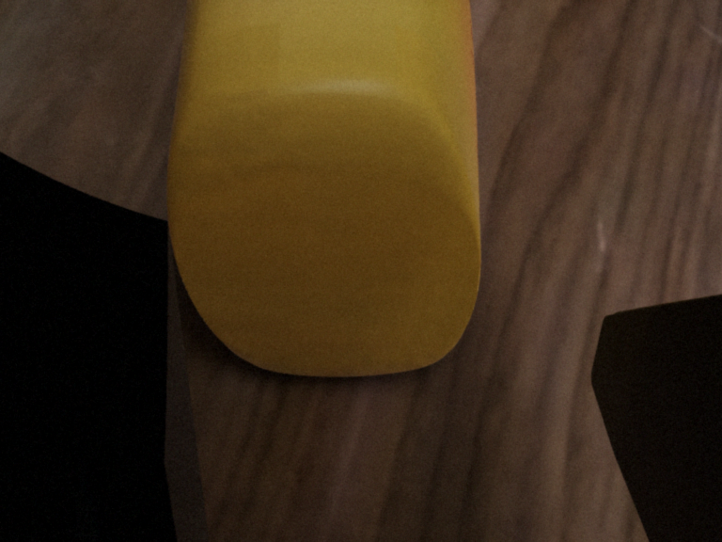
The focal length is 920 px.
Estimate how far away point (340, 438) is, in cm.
19.9
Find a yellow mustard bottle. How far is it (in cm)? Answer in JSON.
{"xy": [334, 255], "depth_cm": 15.4}
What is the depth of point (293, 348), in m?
0.18
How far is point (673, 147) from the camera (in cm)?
24.7
